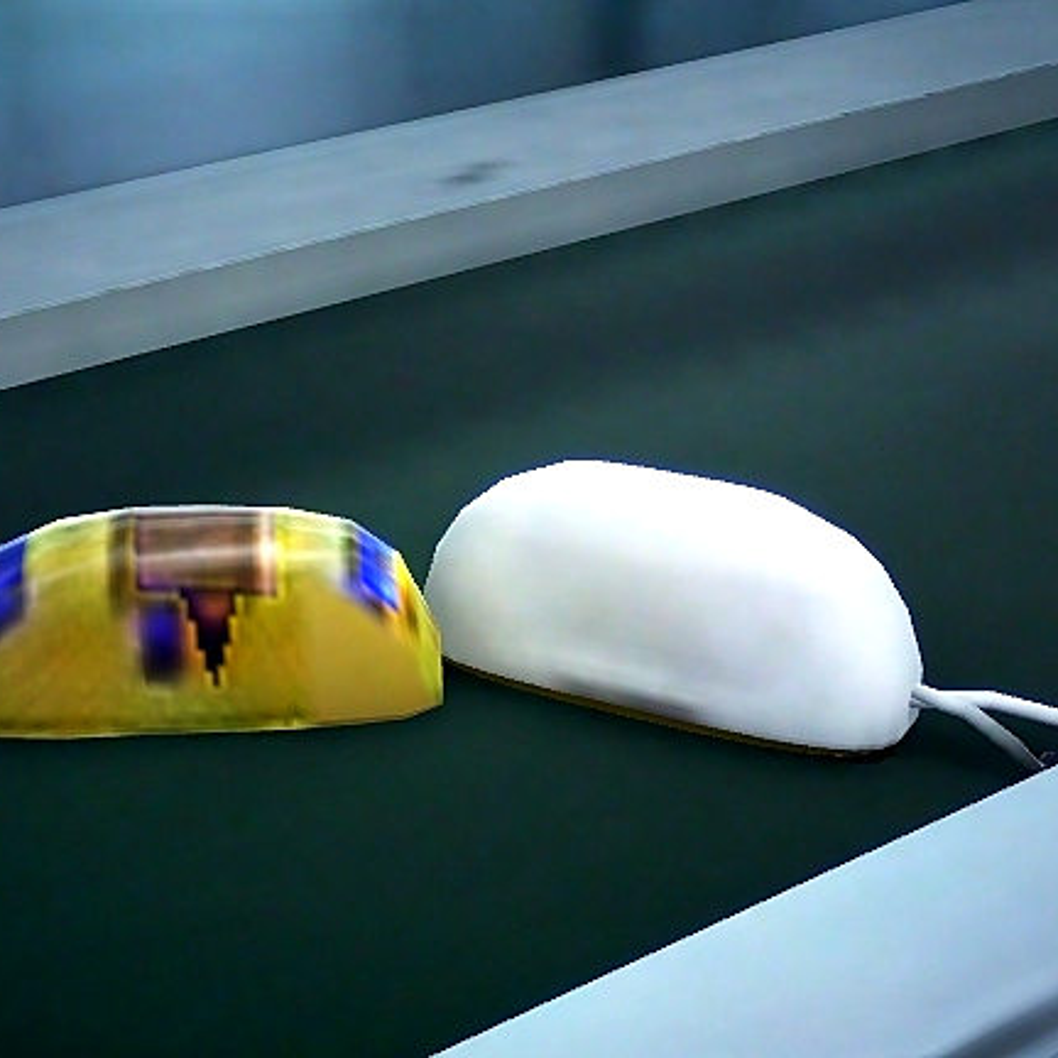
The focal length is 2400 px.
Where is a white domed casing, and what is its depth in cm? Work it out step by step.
Pixel: (591, 554)
Edge pixels: (828, 754), (874, 558)
Size in pixels = √((874 - 828)² + (754 - 558)²) = 201 px
Real size ≈ 3.5 cm
Distance = focal length · real size / size in pixels = 2400 · 3.5 / 201 = 41.8 cm
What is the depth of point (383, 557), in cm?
42.8
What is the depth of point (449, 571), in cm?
44.2
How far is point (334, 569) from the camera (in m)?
0.421
